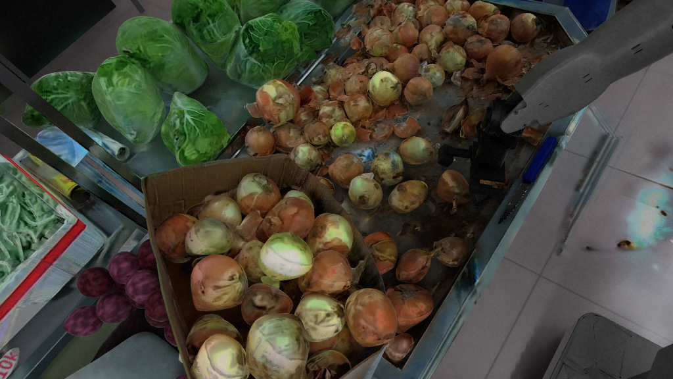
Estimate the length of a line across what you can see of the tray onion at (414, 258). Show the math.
Actual size ~ 6.4 cm
Edge pixels: (406, 252), (428, 269)
Apparent size = sqrt((428 - 406)**2 + (269 - 252)**2) = 28 px
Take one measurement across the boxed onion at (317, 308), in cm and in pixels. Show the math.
Actual size ~ 8.9 cm
Edge pixels: (308, 291), (333, 336)
Apparent size = sqrt((333 - 308)**2 + (336 - 291)**2) = 51 px
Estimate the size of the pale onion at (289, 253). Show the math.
Actual size ~ 9.0 cm
Edge pixels: (261, 269), (307, 244)
Apparent size = sqrt((307 - 261)**2 + (269 - 244)**2) = 52 px
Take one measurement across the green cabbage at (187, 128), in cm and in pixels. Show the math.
Actual size ~ 19.5 cm
Edge pixels: (170, 108), (212, 157)
Apparent size = sqrt((212 - 170)**2 + (157 - 108)**2) = 65 px
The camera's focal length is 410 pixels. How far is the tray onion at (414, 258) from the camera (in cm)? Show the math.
Distance from the camera = focal length * actual size / apparent size = 410 * 6.4 / 28 = 93.7 cm
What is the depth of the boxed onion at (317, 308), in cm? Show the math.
Distance from the camera = focal length * actual size / apparent size = 410 * 8.9 / 51 = 71.5 cm
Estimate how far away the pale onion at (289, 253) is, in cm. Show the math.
Distance from the camera = focal length * actual size / apparent size = 410 * 9.0 / 52 = 71.0 cm
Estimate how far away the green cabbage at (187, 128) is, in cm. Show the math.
Distance from the camera = focal length * actual size / apparent size = 410 * 19.5 / 65 = 123.0 cm
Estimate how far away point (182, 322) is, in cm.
75.4
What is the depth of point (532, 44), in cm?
127.3
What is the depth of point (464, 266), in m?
0.919
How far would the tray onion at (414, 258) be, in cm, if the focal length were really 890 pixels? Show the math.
Distance from the camera = focal length * actual size / apparent size = 890 * 6.4 / 28 = 203.4 cm
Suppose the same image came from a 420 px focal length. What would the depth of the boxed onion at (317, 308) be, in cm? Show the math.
Distance from the camera = focal length * actual size / apparent size = 420 * 8.9 / 51 = 73.3 cm
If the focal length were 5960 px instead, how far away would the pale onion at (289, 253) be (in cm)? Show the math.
Distance from the camera = focal length * actual size / apparent size = 5960 * 9.0 / 52 = 1031.5 cm
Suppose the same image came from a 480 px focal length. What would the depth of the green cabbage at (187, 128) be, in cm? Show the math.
Distance from the camera = focal length * actual size / apparent size = 480 * 19.5 / 65 = 144.0 cm
